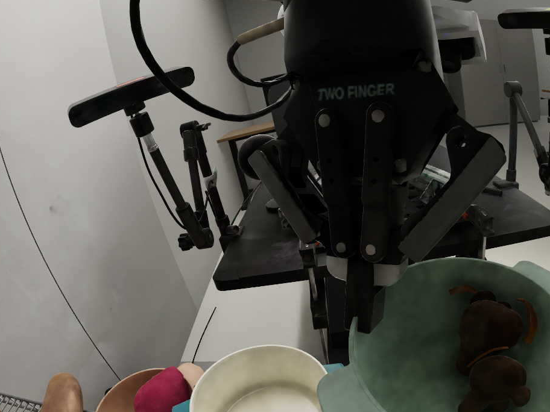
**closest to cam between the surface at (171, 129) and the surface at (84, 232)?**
The surface at (84, 232).

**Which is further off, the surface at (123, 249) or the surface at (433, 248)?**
The surface at (123, 249).

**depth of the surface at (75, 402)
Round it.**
28 centimeters.

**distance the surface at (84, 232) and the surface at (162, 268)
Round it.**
54 centimeters.

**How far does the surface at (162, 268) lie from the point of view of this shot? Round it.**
143 centimeters.

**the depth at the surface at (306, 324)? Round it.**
141 centimeters.

